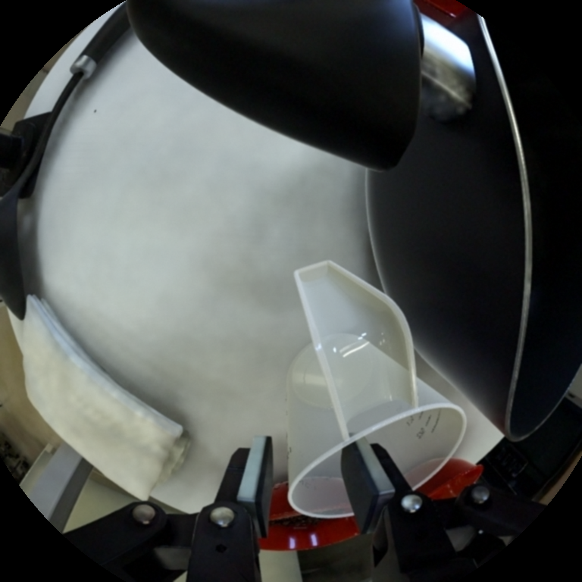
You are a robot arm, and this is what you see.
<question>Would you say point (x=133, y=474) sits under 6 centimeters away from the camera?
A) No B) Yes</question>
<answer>A)</answer>
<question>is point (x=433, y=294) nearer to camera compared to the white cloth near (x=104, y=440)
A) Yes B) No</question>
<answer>A)</answer>
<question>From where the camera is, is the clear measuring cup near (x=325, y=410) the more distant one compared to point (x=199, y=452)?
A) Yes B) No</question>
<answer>B)</answer>
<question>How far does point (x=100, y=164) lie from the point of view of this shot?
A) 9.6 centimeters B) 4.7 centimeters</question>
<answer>A)</answer>
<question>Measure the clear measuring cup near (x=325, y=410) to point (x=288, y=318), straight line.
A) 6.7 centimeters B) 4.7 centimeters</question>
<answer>A)</answer>
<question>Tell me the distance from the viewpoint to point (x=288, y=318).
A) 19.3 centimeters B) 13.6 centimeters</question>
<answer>B)</answer>
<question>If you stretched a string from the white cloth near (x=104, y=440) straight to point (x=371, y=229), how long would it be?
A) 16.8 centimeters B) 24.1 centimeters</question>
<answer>B)</answer>
